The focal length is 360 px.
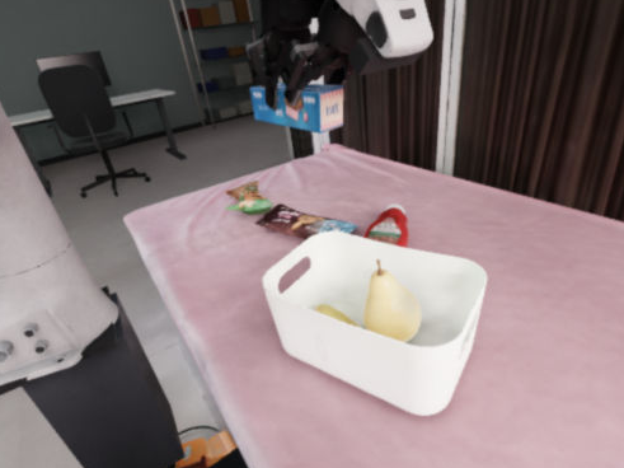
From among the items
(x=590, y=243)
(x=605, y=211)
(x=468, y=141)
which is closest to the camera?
(x=590, y=243)

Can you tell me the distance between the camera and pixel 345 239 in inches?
20.64

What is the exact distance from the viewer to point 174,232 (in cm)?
86.0

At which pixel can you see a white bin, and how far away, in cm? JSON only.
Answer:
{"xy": [450, 322], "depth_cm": 47.5}

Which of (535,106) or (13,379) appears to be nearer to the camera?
(13,379)

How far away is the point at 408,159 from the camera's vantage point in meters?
1.116

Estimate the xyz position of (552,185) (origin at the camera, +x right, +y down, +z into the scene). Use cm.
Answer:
(54.1, -11.0, 82.6)

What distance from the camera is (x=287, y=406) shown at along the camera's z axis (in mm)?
414

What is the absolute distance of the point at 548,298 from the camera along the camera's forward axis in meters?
0.514

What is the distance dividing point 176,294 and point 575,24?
0.883 metres

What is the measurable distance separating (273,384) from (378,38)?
40.5cm

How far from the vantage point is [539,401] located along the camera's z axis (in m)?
0.383

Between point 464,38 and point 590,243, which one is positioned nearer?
point 590,243

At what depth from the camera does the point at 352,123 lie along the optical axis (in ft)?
4.690

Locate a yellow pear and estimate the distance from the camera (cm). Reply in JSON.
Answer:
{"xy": [383, 310], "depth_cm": 43.4}

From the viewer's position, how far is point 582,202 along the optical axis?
79.5 cm

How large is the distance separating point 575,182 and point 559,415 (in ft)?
1.980

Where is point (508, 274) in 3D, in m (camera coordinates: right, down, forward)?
(0.308, 0.063, 0.572)

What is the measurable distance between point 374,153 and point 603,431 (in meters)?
1.083
